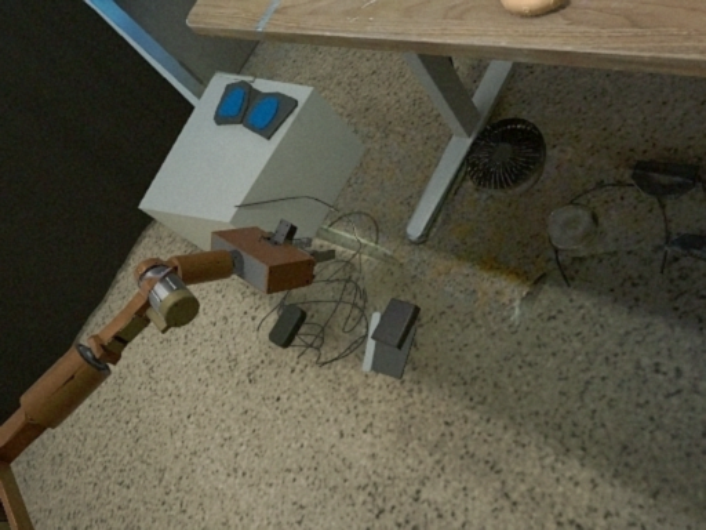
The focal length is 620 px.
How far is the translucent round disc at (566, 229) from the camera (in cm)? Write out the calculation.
Real size ~ 12.0 cm
Endpoints: (545, 229), (599, 229)
Size in pixels = 599 - 545 = 54 px
Distance from the camera = focal length * real size / size in pixels = 620 * 12.0 / 54 = 137.8 cm
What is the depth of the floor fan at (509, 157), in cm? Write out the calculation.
Real size ~ 20.5 cm
Endpoints: (467, 157), (545, 157)
Size in pixels = 545 - 467 = 78 px
Distance from the camera = focal length * real size / size in pixels = 620 * 20.5 / 78 = 162.9 cm
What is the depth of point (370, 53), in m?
2.177
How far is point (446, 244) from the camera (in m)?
1.655
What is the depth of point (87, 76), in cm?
207.4
